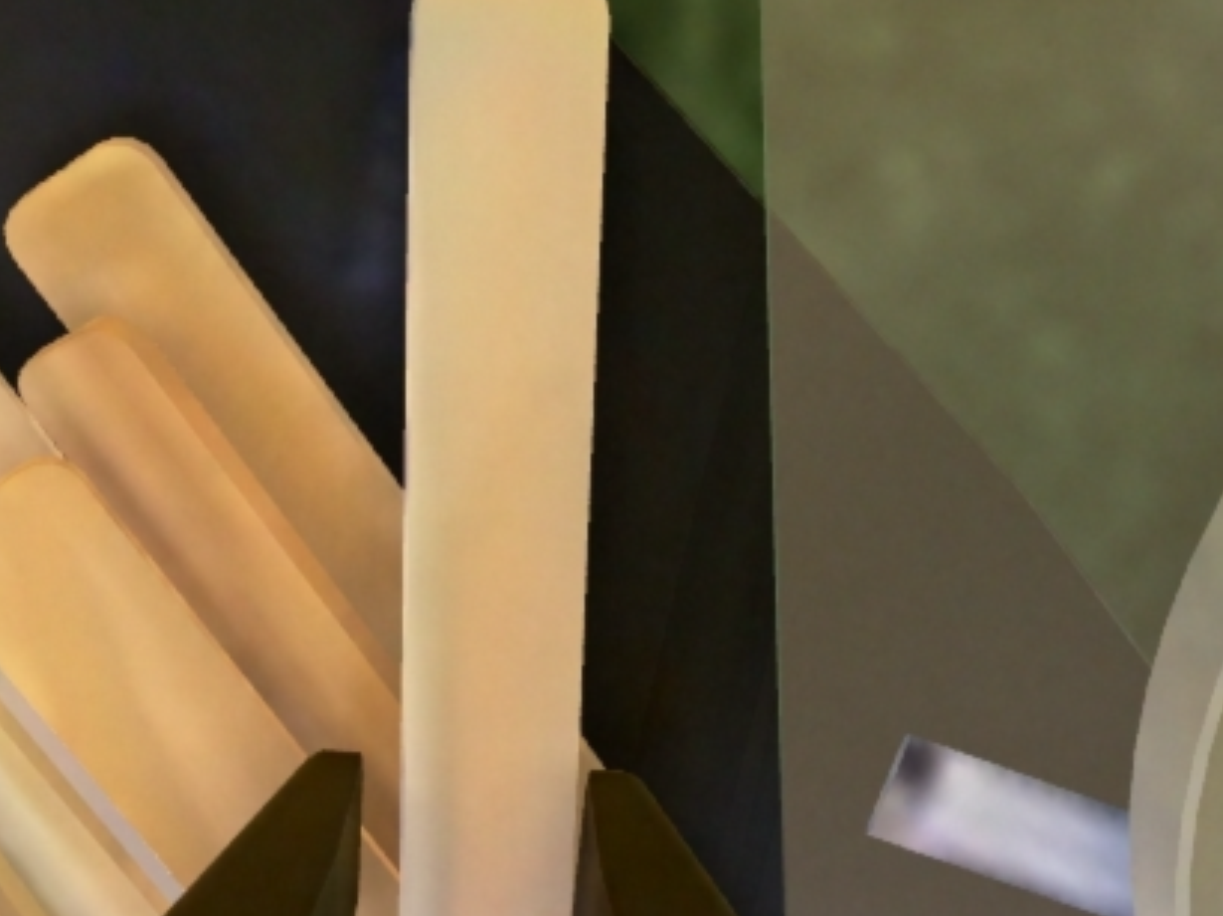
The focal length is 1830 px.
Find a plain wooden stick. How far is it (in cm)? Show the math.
Position in the image: (90, 610)
Edge pixels: (45, 720), (187, 603)
Apparent size = sqrt((187 - 45)**2 + (720 - 603)**2) = 184 px
True size ~ 1.1 cm
Distance from the camera = focal length * true size / apparent size = 1830 * 1.1 / 184 = 10.9 cm
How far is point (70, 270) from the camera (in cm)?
11.0
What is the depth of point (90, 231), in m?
0.109
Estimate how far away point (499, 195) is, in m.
0.102
